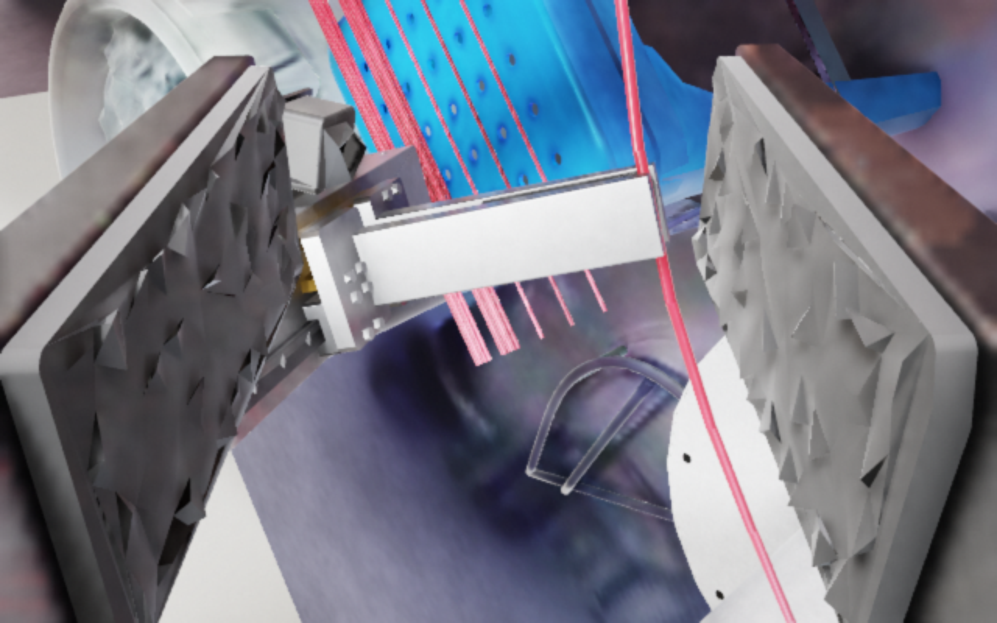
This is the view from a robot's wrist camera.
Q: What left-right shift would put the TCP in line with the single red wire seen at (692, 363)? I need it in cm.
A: Probably 5.7 centimeters to the right.
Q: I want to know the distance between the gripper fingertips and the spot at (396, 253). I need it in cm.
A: It measures 18.2 centimeters.
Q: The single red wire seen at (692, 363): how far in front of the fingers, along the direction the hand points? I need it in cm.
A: About 14.0 centimeters.
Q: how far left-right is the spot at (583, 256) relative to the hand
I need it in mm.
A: Best guess: 23 millimeters to the right.
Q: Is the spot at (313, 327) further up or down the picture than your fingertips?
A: In the picture, the spot at (313, 327) appears further down.
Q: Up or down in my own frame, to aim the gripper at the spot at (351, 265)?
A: It's down in the gripper's frame.
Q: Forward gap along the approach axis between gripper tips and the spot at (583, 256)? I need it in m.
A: Around 0.144 meters forward.
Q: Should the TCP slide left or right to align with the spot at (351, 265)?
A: The answer is left.
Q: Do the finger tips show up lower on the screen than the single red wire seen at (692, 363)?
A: No.
